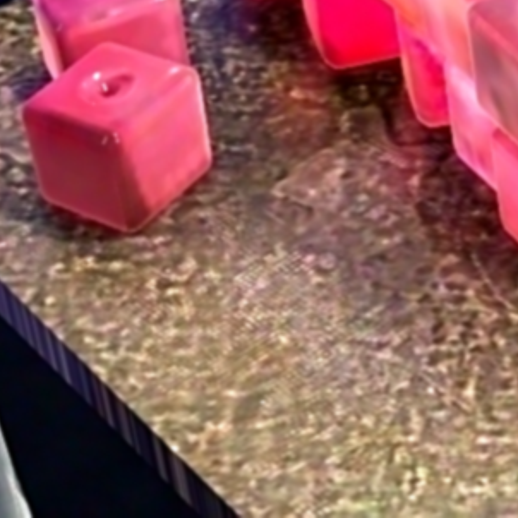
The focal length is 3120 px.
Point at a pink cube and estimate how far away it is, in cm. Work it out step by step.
Position in the image: (110, 160)
Edges: (42, 195), (197, 75)
Size in pixels = sqrt((197 - 42)^2 + (195 - 75)^2) = 196 px
Real size ≈ 8.7 cm
Distance = focal length * real size / size in pixels = 3120 * 8.7 / 196 = 138.5 cm
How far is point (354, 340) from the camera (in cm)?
127.0
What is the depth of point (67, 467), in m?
2.310
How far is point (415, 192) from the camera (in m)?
1.349
